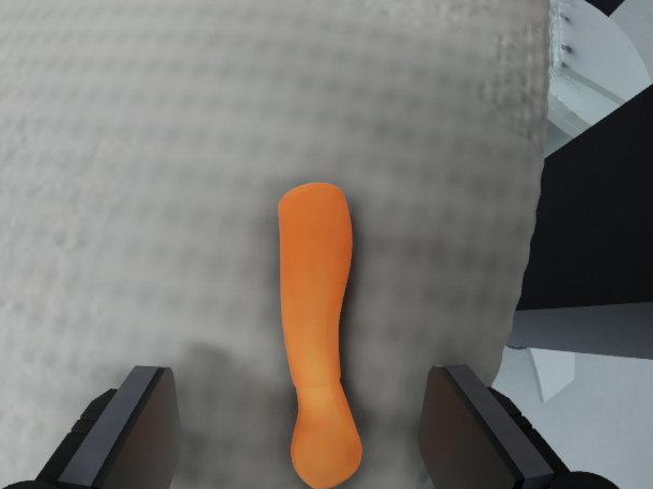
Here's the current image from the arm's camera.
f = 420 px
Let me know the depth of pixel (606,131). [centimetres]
24.7cm.
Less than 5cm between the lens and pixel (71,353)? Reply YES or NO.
NO.
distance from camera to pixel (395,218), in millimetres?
109mm.
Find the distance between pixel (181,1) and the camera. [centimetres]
11.8cm.
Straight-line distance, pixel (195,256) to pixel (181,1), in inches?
3.4in.
